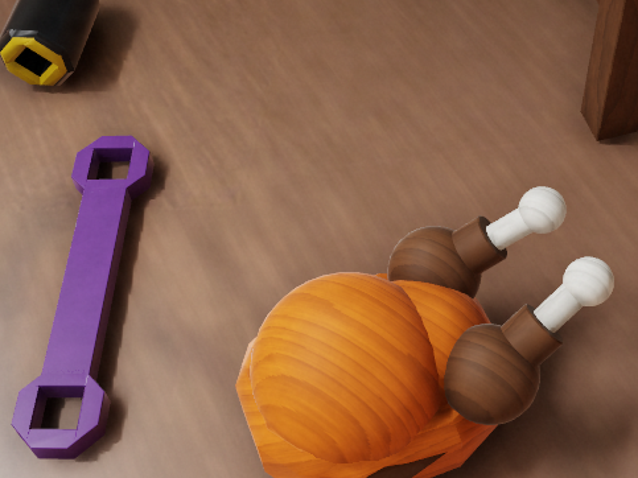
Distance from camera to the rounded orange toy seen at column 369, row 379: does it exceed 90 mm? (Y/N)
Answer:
Y
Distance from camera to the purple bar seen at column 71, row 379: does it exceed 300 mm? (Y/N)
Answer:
N
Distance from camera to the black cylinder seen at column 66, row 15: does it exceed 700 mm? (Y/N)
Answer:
N
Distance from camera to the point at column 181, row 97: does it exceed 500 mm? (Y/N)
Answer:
N
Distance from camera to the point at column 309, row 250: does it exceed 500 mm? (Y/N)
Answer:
N
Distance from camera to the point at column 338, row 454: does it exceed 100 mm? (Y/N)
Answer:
Y
